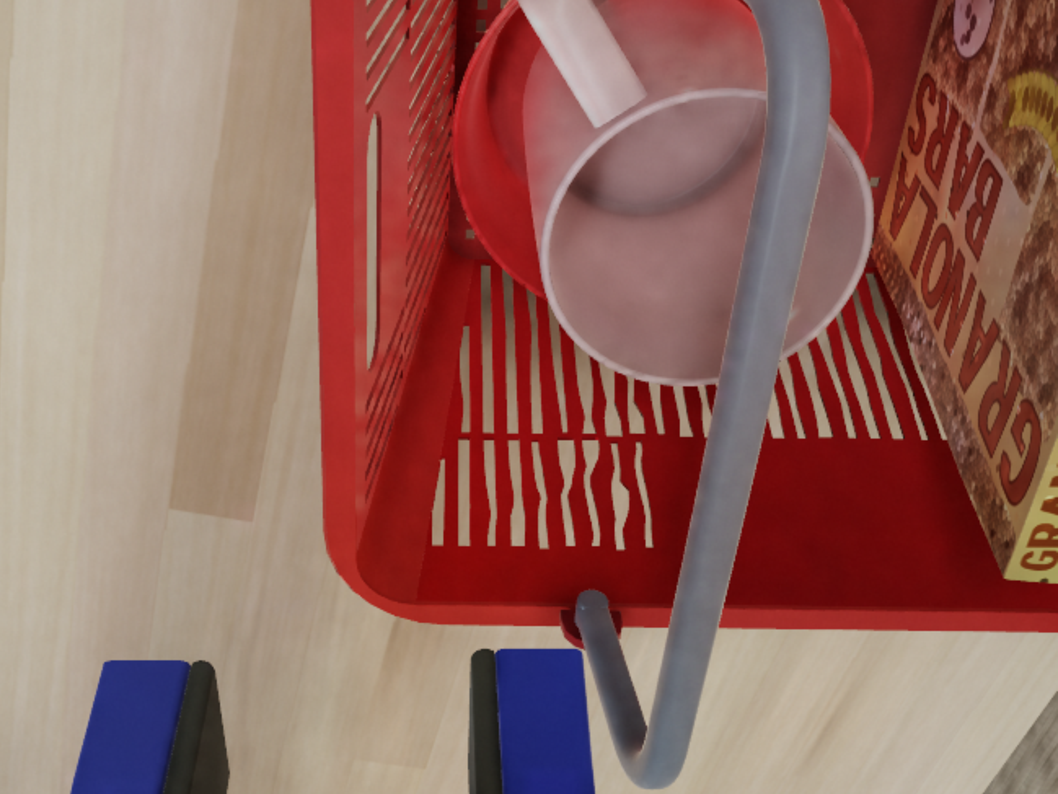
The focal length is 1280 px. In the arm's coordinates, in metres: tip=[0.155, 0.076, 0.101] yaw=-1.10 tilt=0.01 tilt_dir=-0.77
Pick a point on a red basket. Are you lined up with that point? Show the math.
Red basket: pixel (796, 520)
Spot straight below the gripper: (384, 97)
Offset right in the image ≈ 0.115 m
Offset up in the image ≈ -0.123 m
Image right, in the arm's axes = (cos(yaw), sin(yaw)) = (cos(-1.10), sin(-1.10)) = (0.454, -0.891)
Image up, in the arm's axes = (-sin(yaw), cos(yaw)) = (0.891, 0.454)
Move = offset right * image right + offset up * image up = 0.115 * (0.454, -0.891) + (-0.123) * (0.891, 0.454) = (-0.057, -0.158) m
Goal = tip + move = (0.155, 0.076) + (-0.057, -0.158) = (0.098, -0.082) m
Length of the move = sqrt((-0.057)^2 + (-0.158)^2) = 0.168 m
Lined up (within 0.02 m)? 0.168 >= 0.02, so no
